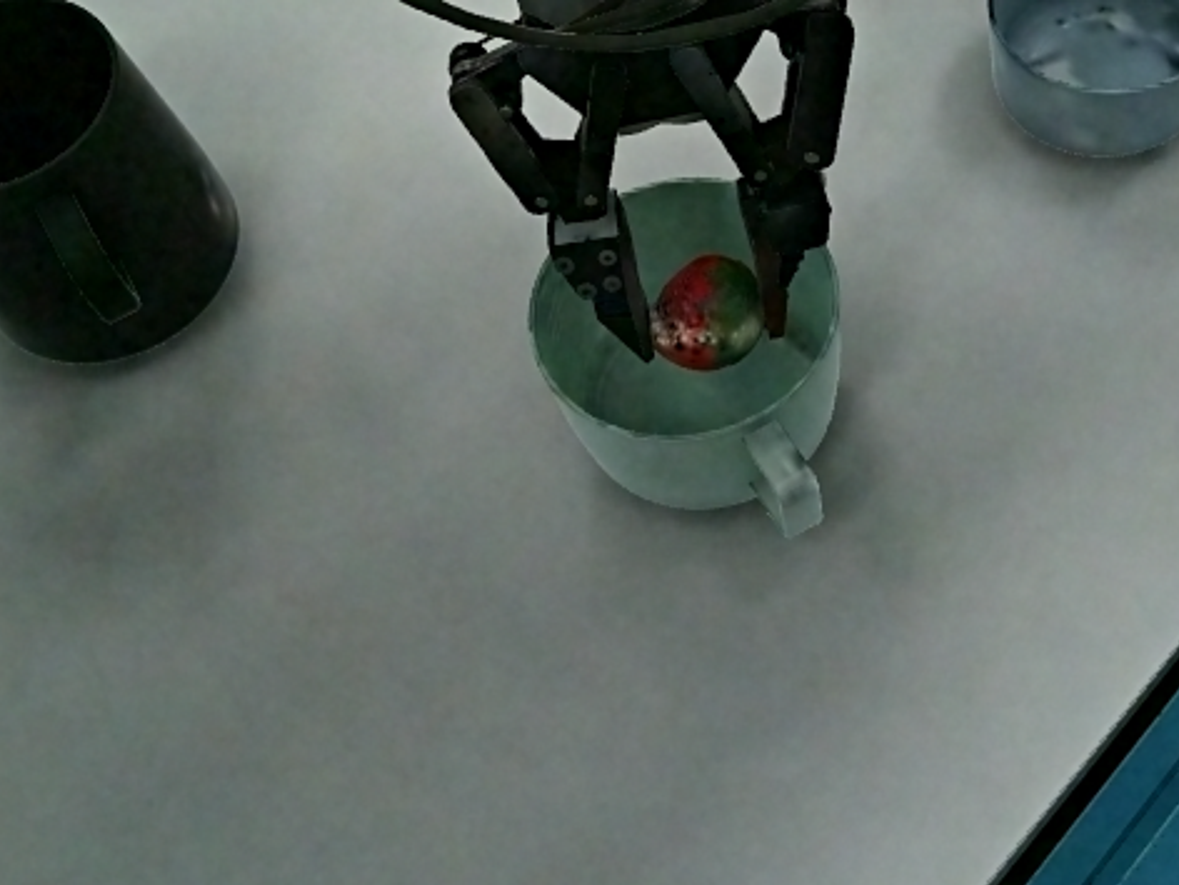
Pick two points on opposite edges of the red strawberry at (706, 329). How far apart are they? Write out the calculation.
Real size ≈ 4.4 cm
Endpoints: (706, 255), (706, 372)
Size in the image = 372 - 255 = 117 px
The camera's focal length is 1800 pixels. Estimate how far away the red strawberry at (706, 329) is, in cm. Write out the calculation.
Distance from the camera = focal length * real size / size in the image = 1800 * 4.4 / 117 = 67.7 cm
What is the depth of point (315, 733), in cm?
73.1
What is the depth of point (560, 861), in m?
0.696
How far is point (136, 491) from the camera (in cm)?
79.4
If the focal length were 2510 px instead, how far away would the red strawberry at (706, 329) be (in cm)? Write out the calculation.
Distance from the camera = focal length * real size / size in the image = 2510 * 4.4 / 117 = 94.4 cm
